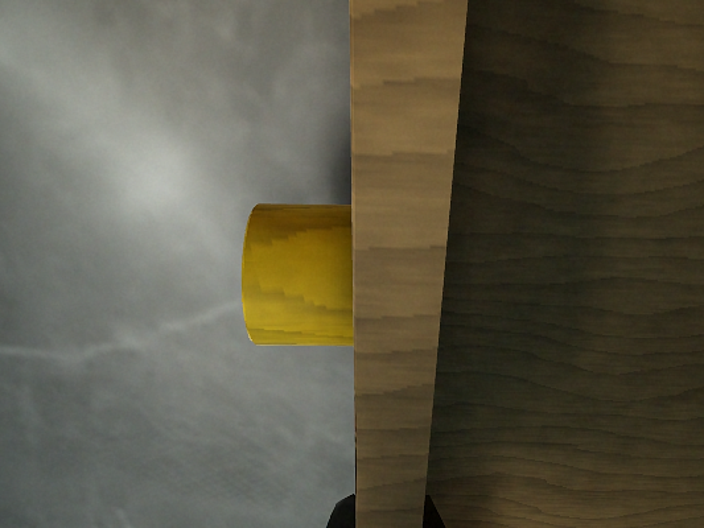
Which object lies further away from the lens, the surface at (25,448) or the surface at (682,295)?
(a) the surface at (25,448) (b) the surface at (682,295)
(a) the surface at (25,448)

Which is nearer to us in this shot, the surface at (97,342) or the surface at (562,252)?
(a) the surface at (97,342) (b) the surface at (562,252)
(b) the surface at (562,252)

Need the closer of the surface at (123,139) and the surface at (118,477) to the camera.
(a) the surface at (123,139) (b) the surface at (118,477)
(a) the surface at (123,139)

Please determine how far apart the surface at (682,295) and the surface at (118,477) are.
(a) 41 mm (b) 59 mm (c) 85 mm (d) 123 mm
(d) 123 mm

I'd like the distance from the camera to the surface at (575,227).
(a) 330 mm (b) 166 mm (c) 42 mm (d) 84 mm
(d) 84 mm

